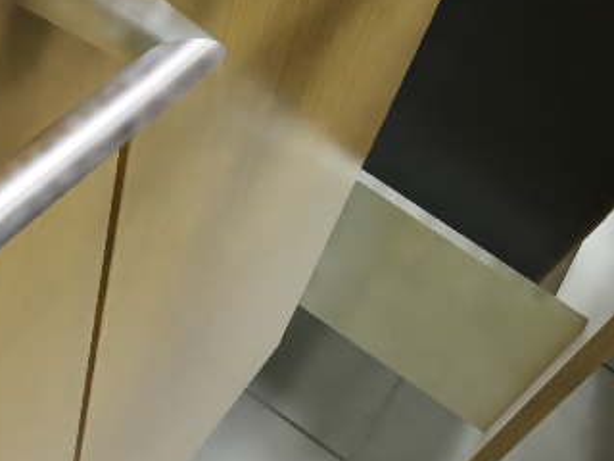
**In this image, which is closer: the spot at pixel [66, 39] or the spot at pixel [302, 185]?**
spot at pixel [66, 39]

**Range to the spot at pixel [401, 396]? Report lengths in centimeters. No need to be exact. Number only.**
101

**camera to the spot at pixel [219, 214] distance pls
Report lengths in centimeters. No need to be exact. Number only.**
37

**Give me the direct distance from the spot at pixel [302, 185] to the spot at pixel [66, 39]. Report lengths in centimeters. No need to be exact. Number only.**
32

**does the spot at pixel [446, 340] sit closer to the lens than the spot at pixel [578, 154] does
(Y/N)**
N

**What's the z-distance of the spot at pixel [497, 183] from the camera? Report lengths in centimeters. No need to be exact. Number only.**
69

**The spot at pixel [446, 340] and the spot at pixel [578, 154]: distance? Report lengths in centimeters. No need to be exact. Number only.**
23

